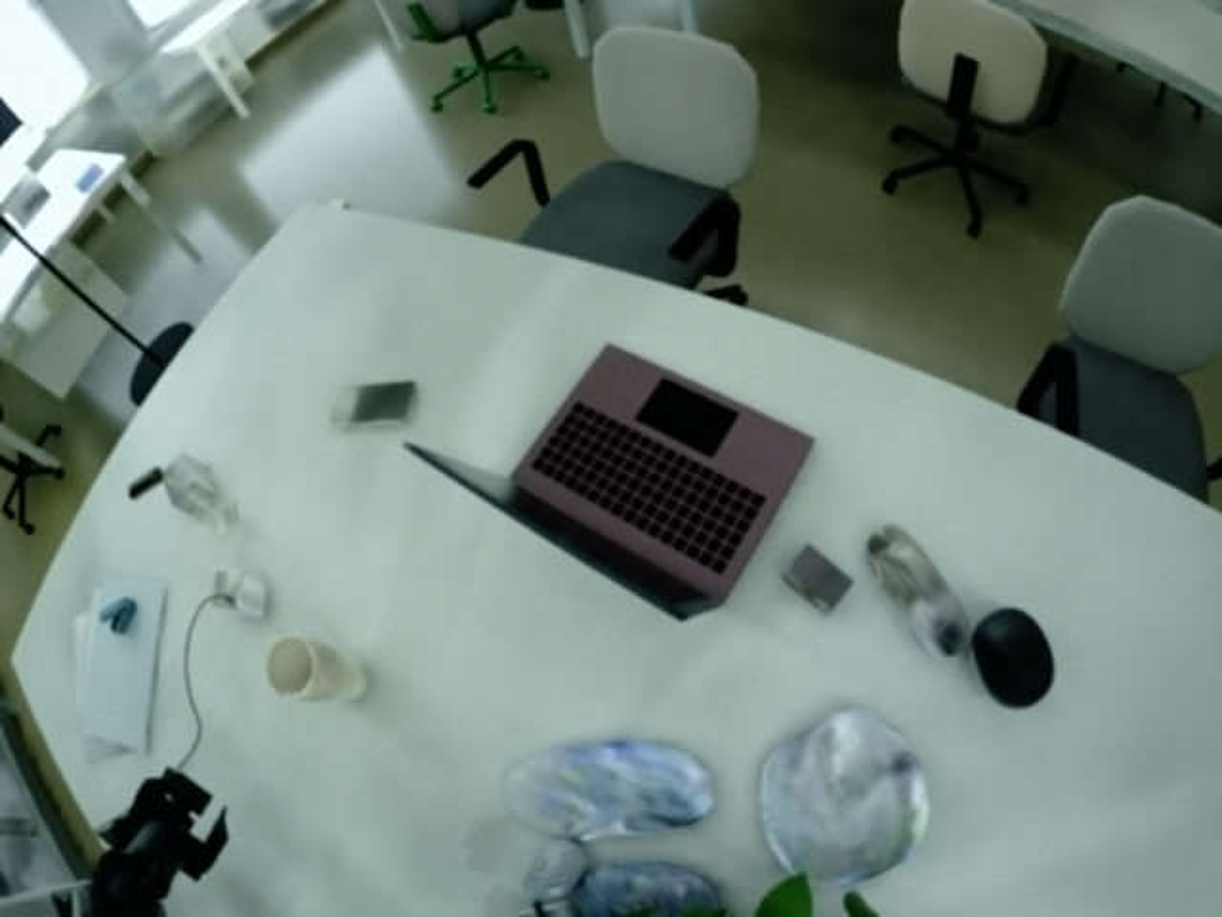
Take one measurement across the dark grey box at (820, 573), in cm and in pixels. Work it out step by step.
Real span ≈ 5.3 cm
Opposite edges: (801, 597), (832, 561)
Apparent span = √((832 − 801)² + (597 − 561)²) = 48 px
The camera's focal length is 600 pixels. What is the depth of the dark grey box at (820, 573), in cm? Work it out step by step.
Depth = focal length × real span ÷ apparent span = 600 × 5.3 ÷ 48 = 66.2 cm
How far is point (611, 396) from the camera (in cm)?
79.6
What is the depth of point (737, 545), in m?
0.68
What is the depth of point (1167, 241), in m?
0.72
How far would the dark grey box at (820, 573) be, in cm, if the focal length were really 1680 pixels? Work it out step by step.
Depth = focal length × real span ÷ apparent span = 1680 × 5.3 ÷ 48 = 185.5 cm
